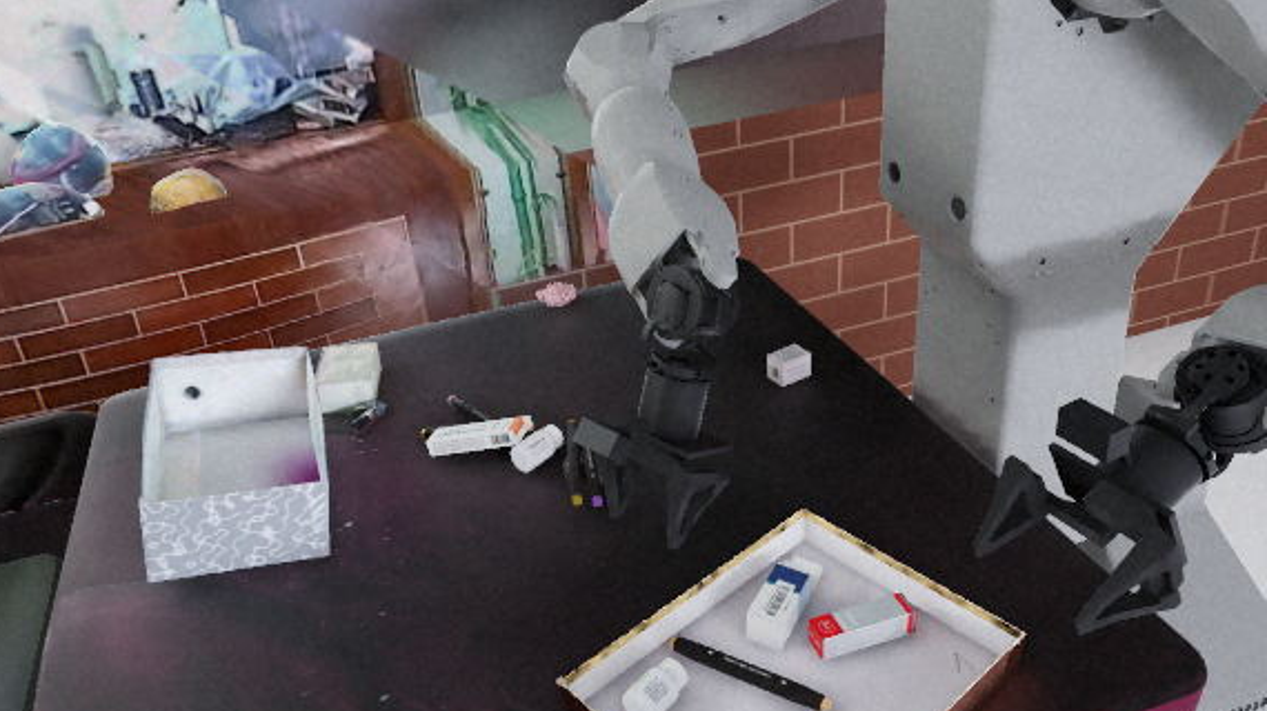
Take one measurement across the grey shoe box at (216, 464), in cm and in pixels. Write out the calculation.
Actual size ≈ 20.5 cm
Edge pixels: (140, 471), (326, 455)
Size in pixels = √((326 − 140)² + (471 − 455)²) = 187 px
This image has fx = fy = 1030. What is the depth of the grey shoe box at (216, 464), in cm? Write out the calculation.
Distance = focal length × actual size / size in pixels = 1030 × 20.5 / 187 = 112.9 cm
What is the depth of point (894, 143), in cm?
116.4
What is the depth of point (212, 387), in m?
1.325
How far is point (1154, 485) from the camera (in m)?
0.756
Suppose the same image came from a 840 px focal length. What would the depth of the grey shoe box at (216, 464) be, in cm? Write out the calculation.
Distance = focal length × actual size / size in pixels = 840 × 20.5 / 187 = 92.1 cm
